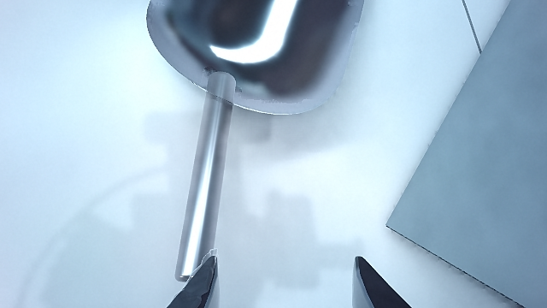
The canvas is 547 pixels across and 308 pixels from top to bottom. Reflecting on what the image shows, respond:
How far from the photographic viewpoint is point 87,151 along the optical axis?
263mm

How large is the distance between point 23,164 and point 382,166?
267 millimetres

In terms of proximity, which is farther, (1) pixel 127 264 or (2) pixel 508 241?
(1) pixel 127 264

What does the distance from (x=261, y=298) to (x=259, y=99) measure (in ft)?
0.450

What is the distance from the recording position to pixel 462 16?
9.50 inches

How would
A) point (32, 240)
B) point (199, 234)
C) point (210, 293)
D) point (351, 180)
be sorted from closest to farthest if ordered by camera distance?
point (210, 293) < point (199, 234) < point (351, 180) < point (32, 240)

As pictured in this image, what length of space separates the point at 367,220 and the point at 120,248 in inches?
7.02

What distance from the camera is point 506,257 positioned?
0.171 metres

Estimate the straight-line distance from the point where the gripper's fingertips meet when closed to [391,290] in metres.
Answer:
0.032

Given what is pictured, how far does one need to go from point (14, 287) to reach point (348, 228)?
0.251 m

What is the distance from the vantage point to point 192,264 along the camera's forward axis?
164 millimetres

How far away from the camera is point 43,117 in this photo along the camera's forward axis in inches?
10.56

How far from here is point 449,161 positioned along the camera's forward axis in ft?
0.716

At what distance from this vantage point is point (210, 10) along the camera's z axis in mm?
248

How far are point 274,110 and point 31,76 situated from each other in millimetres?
197

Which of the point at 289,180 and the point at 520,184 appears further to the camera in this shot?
the point at 289,180

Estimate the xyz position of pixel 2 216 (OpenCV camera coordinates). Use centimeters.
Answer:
(-20.6, 4.8, 26.7)

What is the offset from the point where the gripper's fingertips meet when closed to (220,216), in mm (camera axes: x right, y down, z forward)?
(-43, 8, 138)

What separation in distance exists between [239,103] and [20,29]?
19.3 centimetres

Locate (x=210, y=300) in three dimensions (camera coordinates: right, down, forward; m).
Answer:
(-0.016, 0.038, 0.091)

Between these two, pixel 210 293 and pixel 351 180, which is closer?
pixel 210 293

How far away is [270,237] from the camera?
24.5 cm

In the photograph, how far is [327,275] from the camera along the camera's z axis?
240 millimetres

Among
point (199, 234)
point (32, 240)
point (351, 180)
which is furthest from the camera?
point (32, 240)

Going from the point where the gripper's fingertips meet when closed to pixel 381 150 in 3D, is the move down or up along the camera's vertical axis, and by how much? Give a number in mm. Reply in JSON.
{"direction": "up", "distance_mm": 39}

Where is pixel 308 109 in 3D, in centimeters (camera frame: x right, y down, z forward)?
(2.1, -2.7, 21.2)

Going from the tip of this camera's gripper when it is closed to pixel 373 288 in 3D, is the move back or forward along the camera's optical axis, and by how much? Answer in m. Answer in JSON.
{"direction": "back", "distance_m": 0.018}
